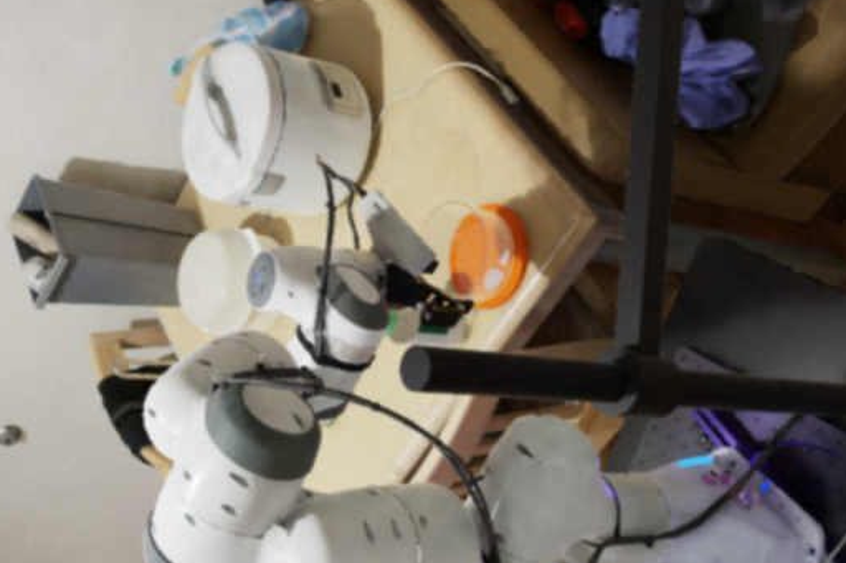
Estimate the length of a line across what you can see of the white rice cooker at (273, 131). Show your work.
Real span: about 32.9 cm
Edge pixels: (185, 111), (368, 154)
Span in pixels = sqrt((368 - 185)^2 + (154 - 111)^2) = 188 px
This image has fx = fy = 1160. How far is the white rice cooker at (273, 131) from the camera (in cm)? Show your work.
Depth = focal length * real span / span in pixels = 1160 * 32.9 / 188 = 203.0 cm
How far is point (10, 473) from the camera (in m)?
2.91
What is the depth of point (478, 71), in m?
1.92
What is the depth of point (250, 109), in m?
1.86
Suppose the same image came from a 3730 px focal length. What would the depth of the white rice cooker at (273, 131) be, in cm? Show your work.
Depth = focal length * real span / span in pixels = 3730 * 32.9 / 188 = 652.8 cm
